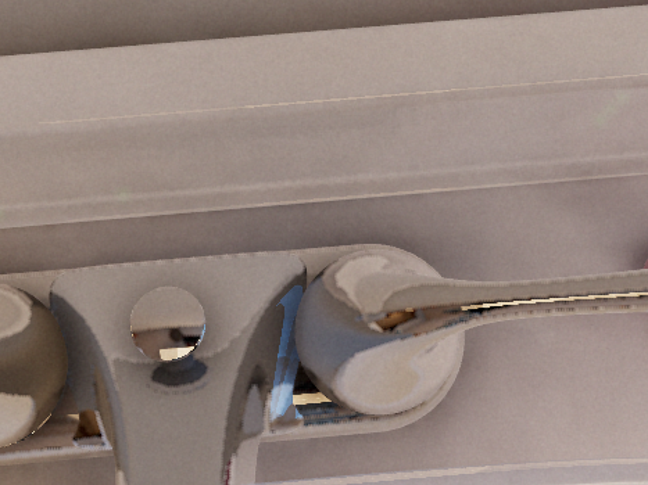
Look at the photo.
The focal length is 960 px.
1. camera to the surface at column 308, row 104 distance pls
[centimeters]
21.5 centimeters
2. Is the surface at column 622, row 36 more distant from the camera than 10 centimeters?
yes
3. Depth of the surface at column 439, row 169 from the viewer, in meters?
0.266 meters
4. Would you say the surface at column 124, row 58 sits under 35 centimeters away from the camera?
yes
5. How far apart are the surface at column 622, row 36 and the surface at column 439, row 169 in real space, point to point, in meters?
0.065 meters
